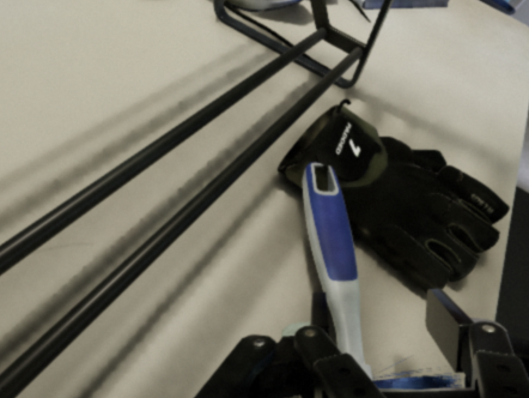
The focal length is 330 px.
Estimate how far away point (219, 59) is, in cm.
32.8
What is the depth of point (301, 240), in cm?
23.1
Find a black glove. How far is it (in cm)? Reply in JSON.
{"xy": [442, 211], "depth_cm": 24.1}
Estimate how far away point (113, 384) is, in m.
0.16
